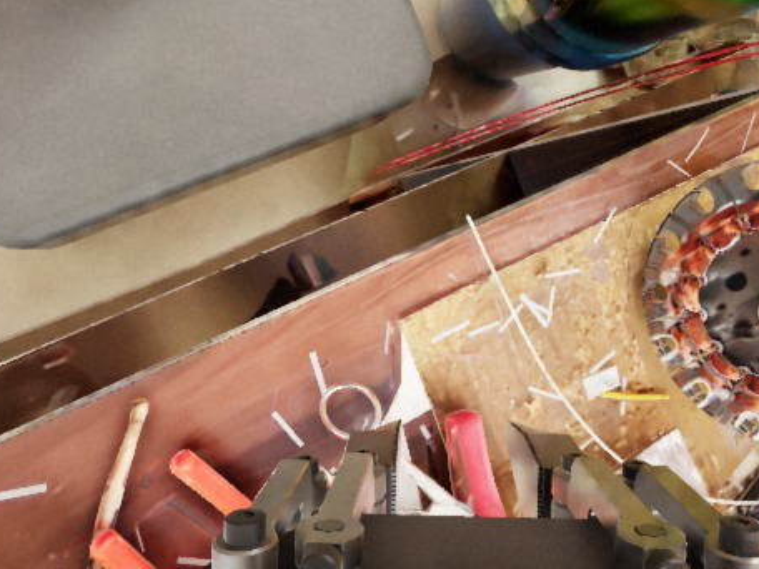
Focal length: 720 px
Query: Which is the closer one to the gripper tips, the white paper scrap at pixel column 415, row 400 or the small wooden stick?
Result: the white paper scrap
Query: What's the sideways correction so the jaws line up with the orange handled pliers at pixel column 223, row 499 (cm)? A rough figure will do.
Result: 9cm left
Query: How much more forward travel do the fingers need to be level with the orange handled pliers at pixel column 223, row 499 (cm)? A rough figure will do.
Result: roughly 7cm
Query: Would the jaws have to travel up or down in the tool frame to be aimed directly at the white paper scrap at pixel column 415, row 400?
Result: down
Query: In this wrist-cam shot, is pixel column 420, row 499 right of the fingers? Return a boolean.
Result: false
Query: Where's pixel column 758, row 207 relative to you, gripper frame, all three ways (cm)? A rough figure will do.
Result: 14cm right, 7cm up and 10cm forward
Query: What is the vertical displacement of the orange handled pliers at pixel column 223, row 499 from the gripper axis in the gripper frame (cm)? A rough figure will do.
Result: 5cm down
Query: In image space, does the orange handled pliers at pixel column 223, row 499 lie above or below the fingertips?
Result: below
